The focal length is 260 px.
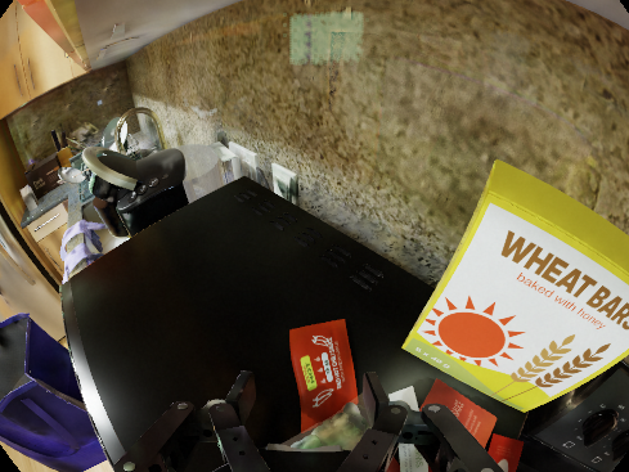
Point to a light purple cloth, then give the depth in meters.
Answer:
[75, 257], 0.620 meters

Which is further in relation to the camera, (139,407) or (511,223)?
(139,407)

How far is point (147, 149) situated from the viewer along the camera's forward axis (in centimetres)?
127.4

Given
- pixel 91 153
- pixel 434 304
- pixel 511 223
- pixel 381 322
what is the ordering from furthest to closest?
pixel 91 153
pixel 381 322
pixel 434 304
pixel 511 223

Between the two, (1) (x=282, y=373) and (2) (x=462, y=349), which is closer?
(2) (x=462, y=349)

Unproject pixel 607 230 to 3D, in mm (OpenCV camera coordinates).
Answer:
(149, -2, 73)

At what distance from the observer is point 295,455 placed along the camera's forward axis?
0.246ft

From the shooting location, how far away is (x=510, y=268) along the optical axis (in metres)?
0.100

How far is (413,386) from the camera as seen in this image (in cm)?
17.2

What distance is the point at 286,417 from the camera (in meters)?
0.158

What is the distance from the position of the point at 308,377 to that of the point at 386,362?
6.4 cm

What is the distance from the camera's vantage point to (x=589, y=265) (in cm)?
6.8

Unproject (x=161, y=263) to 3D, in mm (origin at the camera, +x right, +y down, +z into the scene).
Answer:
(-175, 31, 265)

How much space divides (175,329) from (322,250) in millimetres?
170

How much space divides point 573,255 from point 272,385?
0.673ft

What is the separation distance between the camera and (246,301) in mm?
233

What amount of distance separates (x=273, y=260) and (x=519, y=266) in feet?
0.732

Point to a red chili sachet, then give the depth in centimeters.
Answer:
[318,355], 18.9 centimeters

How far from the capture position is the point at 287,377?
18.2cm
